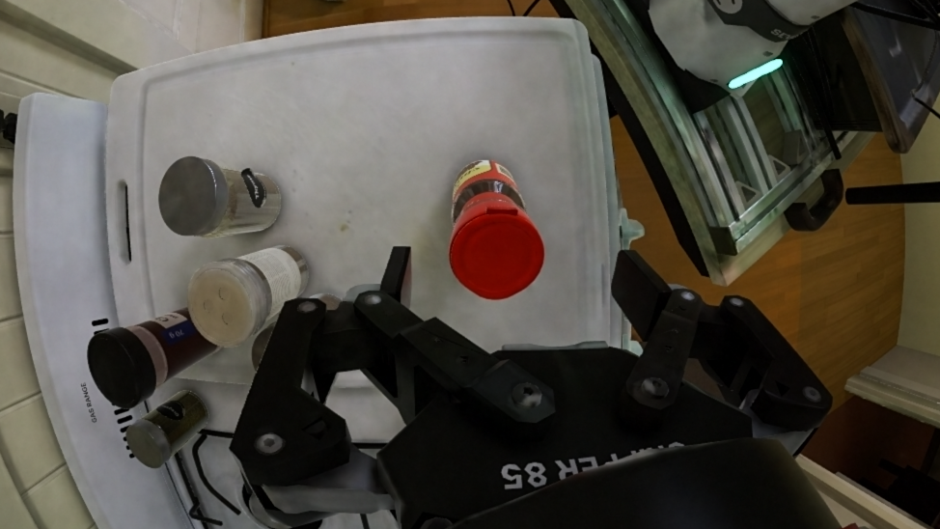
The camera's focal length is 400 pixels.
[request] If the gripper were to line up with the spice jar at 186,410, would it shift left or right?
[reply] left
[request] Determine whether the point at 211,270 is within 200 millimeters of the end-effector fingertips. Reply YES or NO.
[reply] YES
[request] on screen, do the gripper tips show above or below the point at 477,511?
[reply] above
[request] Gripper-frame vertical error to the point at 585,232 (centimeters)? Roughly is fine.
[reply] down 4
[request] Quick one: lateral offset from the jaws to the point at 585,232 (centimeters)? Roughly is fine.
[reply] right 8
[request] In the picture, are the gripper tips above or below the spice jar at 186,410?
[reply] above
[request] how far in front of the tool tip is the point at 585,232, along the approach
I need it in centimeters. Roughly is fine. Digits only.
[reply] 12
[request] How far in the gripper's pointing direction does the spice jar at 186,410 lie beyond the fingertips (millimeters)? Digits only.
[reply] 58
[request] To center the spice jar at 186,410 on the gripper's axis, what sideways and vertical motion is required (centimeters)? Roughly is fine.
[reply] left 28, down 20
